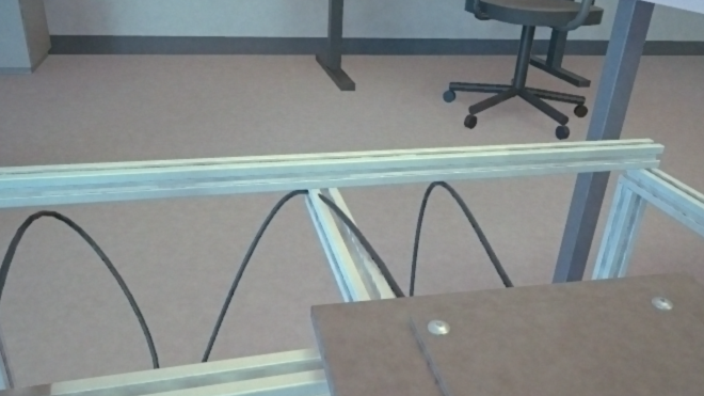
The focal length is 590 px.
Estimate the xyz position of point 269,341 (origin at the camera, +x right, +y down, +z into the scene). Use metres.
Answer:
(-0.162, 0.280, 1.151)

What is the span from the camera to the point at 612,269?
531mm

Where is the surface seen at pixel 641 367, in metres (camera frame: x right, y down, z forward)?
(0.110, 0.064, 0.218)

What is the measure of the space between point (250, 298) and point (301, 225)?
34.6 centimetres

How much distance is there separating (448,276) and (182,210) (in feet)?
2.459

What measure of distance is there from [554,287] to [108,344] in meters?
1.048

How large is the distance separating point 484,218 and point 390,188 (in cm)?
31.4

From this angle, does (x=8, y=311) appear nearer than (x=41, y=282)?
Yes

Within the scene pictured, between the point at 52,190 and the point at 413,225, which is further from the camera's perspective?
the point at 413,225

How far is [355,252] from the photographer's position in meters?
0.356

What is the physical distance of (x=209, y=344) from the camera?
49.8cm

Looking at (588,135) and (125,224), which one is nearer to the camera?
(588,135)

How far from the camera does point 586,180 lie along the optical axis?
1041 mm

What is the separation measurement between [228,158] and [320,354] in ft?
0.718

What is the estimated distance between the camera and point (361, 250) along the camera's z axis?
1.142 feet

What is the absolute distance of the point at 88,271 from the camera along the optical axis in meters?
1.340

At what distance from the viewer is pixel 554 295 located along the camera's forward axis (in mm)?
263

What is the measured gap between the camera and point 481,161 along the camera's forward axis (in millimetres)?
445

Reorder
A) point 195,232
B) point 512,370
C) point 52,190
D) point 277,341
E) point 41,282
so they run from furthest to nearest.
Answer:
point 195,232 → point 41,282 → point 277,341 → point 52,190 → point 512,370

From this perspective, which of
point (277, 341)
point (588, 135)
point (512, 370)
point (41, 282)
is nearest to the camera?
point (512, 370)

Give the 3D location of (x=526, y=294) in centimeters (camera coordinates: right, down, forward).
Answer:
(7.9, 4.3, 26.2)

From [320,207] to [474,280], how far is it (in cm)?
104.6

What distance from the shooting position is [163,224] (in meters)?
1.550
